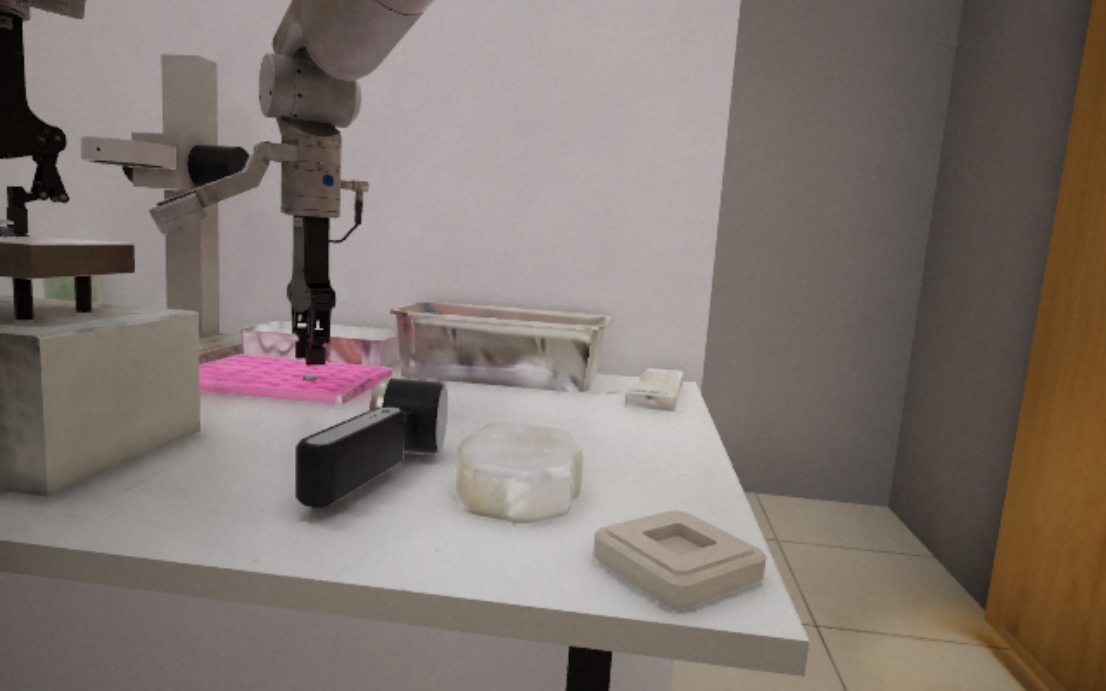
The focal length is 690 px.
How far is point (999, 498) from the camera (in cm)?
187.4
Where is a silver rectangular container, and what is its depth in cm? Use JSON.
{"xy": [526, 363], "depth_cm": 79.1}
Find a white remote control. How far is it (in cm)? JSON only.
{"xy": [643, 391], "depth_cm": 74.7}
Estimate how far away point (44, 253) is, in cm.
43.8
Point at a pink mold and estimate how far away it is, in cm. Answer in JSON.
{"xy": [232, 379], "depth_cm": 70.8}
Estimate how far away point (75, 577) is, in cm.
36.0
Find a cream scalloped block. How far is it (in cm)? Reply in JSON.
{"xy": [507, 472], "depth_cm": 42.3}
